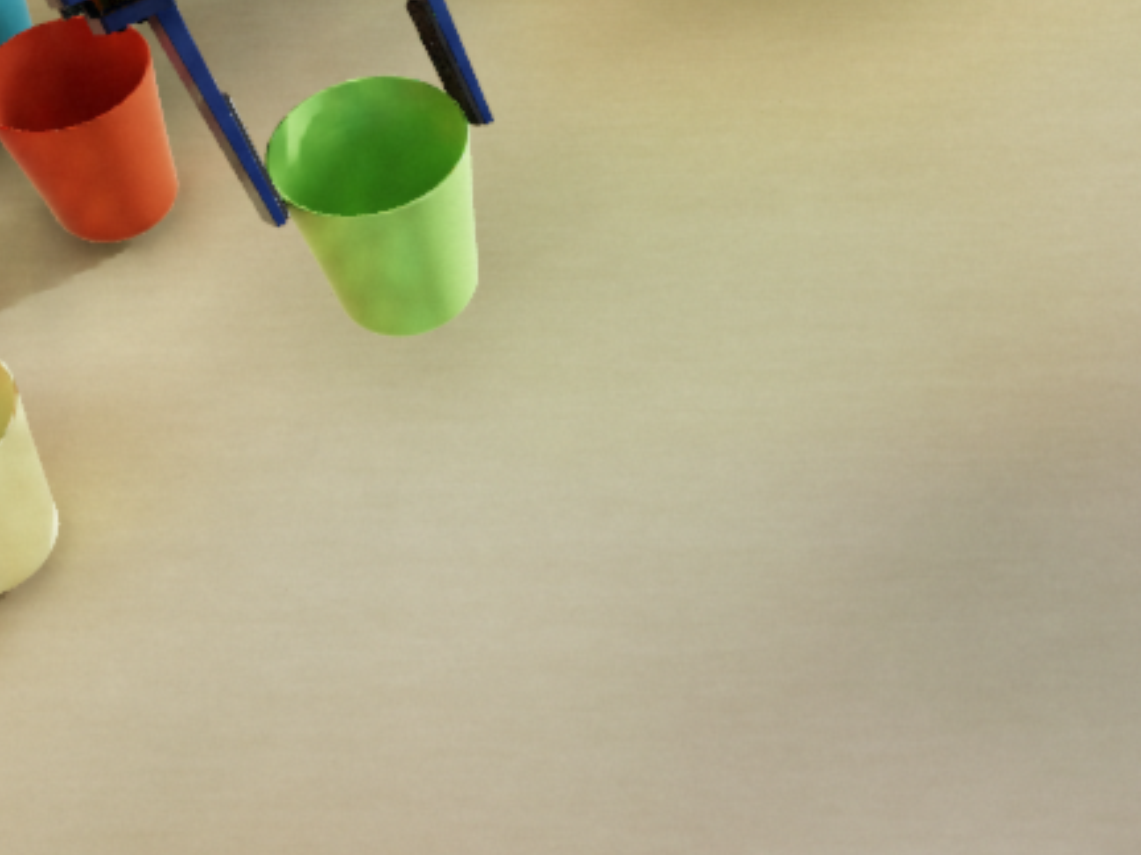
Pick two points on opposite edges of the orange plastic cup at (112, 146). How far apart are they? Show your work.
Real span ~ 10.2 cm
Endpoints: (27, 29), (164, 216)
Span in the image = sqrt((164 - 27)**2 + (216 - 29)**2) = 232 px
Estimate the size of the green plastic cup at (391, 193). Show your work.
Real span ~ 10.2 cm
Endpoints: (337, 84), (454, 317)
Span in the image = sqrt((454 - 337)**2 + (317 - 84)**2) = 261 px
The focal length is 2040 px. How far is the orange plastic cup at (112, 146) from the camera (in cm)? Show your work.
Depth = focal length * real span / span in the image = 2040 * 10.2 / 232 = 89.7 cm
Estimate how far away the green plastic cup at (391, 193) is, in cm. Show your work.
Depth = focal length * real span / span in the image = 2040 * 10.2 / 261 = 79.7 cm
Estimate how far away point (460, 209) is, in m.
0.780
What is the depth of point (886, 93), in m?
1.000
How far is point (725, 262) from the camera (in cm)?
92.9
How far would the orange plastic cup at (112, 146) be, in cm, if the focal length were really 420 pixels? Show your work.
Depth = focal length * real span / span in the image = 420 * 10.2 / 232 = 18.5 cm
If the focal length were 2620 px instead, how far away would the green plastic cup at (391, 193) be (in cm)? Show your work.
Depth = focal length * real span / span in the image = 2620 * 10.2 / 261 = 102.4 cm
